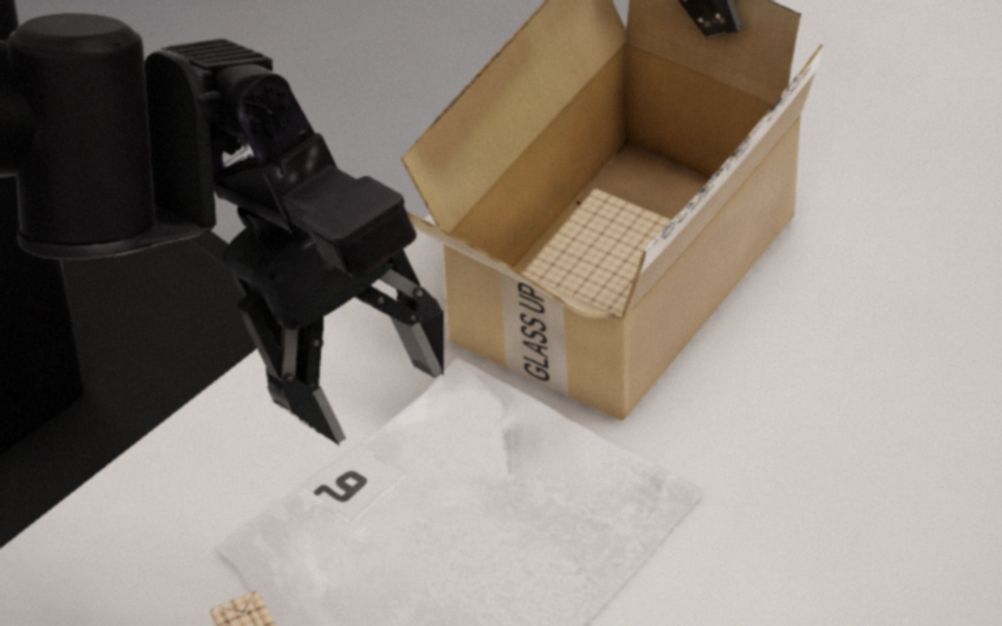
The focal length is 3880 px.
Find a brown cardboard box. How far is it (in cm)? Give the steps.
Location: (604, 132)
Opposite edges: (487, 62), (743, 276)
Apparent size = sqrt((743 - 487)**2 + (276 - 62)**2) = 334 px
Real size ~ 22.8 cm
Distance from the camera = focal length * real size / apparent size = 3880 * 22.8 / 334 = 264.9 cm
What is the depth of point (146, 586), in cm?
245.8
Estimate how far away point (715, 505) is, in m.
2.484
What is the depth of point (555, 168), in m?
2.622
